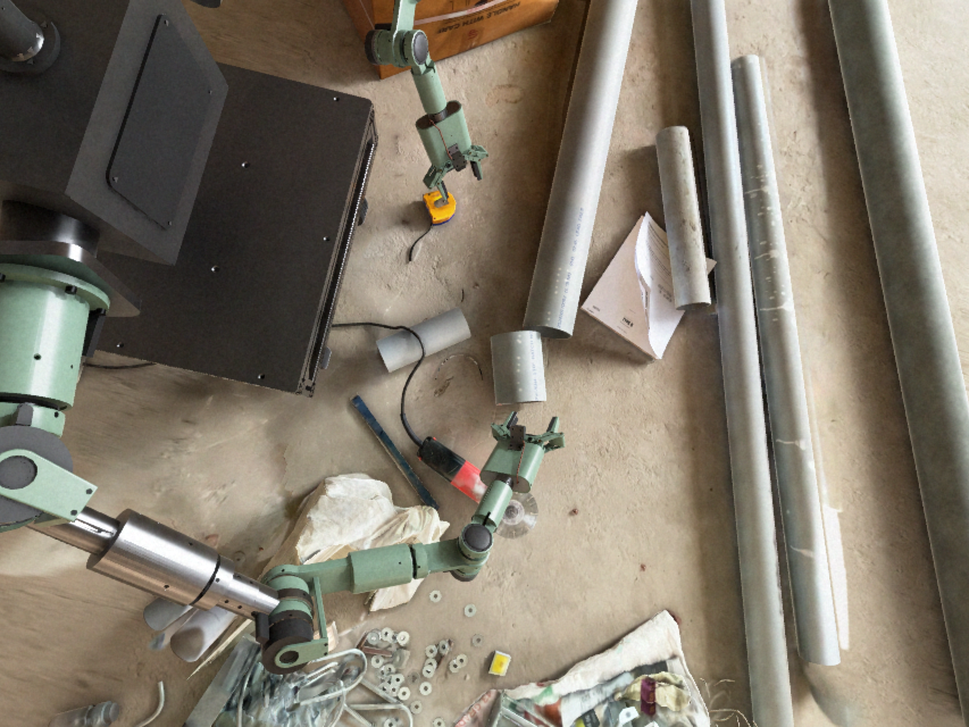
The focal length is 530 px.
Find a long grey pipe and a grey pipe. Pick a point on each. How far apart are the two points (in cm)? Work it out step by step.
Long grey pipe: pixel (769, 307), depth ≈ 125.4 cm
Grey pipe: pixel (967, 573), depth ≈ 117.3 cm
Difference across the image ≈ 71.3 cm
Depth difference = 125.4 - 117.3 = 8.1 cm
Total distance = √(difference across the image² + depth difference²) = √(71.3² + 8.1²) = 71.8 cm
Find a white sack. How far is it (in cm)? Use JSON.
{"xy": [590, 677], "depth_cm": 115.5}
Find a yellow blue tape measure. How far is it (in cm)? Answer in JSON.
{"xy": [435, 210], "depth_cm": 126.1}
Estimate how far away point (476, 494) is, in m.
1.153
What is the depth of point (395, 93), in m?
1.325
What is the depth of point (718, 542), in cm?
123.9
